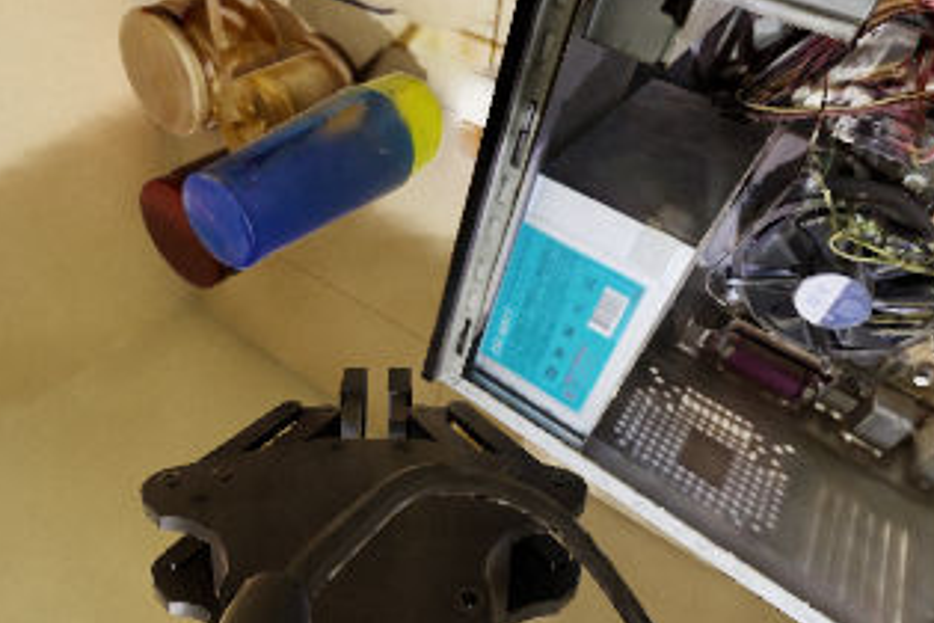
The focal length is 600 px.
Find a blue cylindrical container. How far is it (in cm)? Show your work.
Location: (375, 129)
Edges: (315, 104), (371, 204)
Size in the image = √((371 - 315)² + (204 - 104)²) = 115 px
True size ≈ 8.0 cm
Distance from the camera = focal length · true size / size in the image = 600 · 8.0 / 115 = 41.7 cm
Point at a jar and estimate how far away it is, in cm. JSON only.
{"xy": [247, 28], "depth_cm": 52.5}
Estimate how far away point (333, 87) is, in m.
0.51
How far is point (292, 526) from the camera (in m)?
0.11
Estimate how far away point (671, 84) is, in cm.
35.4
